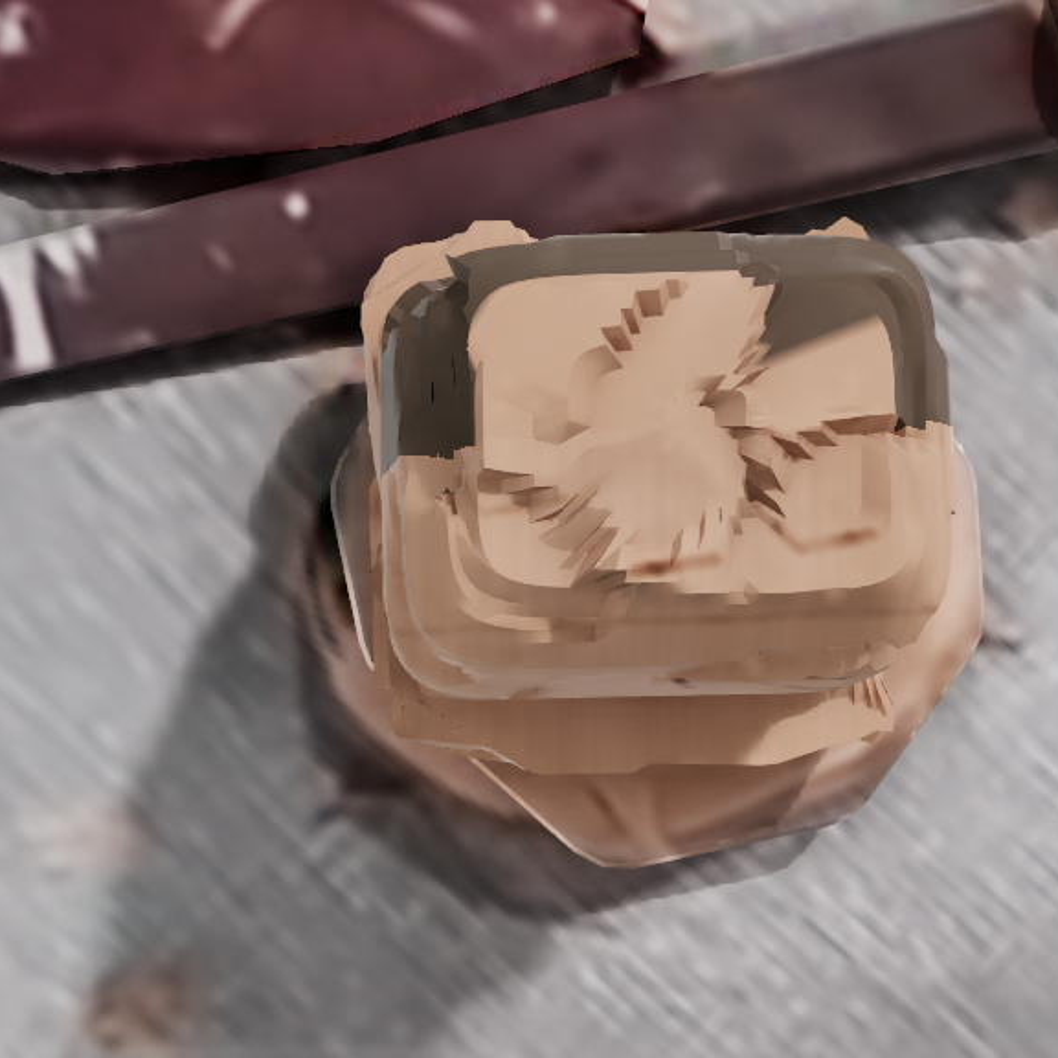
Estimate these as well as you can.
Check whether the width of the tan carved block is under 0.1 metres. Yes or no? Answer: Yes.
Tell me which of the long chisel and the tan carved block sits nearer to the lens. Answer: Closer: the tan carved block
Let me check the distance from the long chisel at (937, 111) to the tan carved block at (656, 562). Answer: ~0.123 metres
